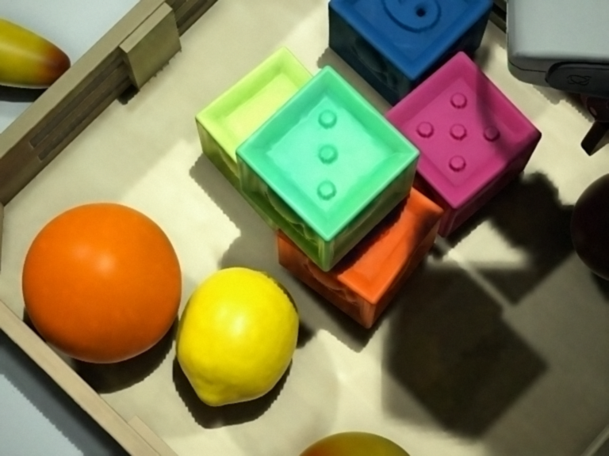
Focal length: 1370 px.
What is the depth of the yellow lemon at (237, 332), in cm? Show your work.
True span ~ 6.0 cm
Endpoints: (225, 404), (248, 269)
Span in pixels = sqrt((248 - 225)**2 + (404 - 269)**2) = 137 px
Distance from the camera = focal length * true span / span in pixels = 1370 * 6.0 / 137 = 60.0 cm
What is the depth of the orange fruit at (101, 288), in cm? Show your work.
True span ~ 7.0 cm
Endpoints: (101, 202), (101, 363)
Span in pixels = 363 - 202 = 161 px
Distance from the camera = focal length * true span / span in pixels = 1370 * 7.0 / 161 = 59.6 cm
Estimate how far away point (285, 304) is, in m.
0.601
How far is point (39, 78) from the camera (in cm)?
65.3
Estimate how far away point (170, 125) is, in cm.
66.5
